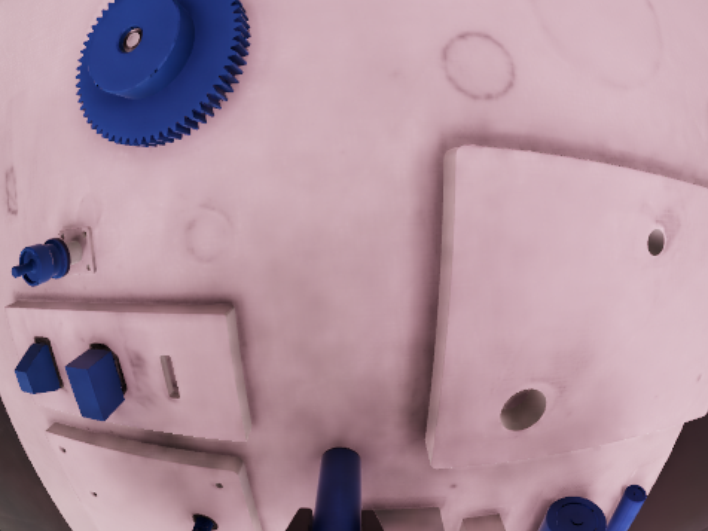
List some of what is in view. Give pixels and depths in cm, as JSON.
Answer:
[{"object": "large blue round gear", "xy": [186, 21], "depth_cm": 7.9}, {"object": "small blue stepped cylinder", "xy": [57, 262], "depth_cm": 9.3}, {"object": "small blue block", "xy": [30, 375], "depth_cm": 9.6}, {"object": "thin blue rod", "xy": [616, 522], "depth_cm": 12.9}]

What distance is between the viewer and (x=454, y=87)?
0.098 meters

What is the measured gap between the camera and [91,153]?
102mm

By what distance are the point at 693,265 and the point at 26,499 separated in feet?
1.428

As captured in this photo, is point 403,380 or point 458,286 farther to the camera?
point 403,380

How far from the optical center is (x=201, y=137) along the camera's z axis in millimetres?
102

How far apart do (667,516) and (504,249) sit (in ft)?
0.924

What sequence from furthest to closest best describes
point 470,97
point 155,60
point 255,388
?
point 255,388, point 470,97, point 155,60

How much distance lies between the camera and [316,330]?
0.115 m

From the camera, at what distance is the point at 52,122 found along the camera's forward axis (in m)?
0.099

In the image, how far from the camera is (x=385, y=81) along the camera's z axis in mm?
98

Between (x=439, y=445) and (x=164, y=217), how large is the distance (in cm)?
11.8

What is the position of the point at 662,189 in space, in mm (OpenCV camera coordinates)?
(102, -27, 88)

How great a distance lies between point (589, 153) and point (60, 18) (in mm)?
208

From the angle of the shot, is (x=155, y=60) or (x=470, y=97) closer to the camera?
(x=155, y=60)

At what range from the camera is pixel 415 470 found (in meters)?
0.127

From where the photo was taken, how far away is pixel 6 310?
0.350 ft

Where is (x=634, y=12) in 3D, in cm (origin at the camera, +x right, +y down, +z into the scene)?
(10.7, -10.0, 8.6)
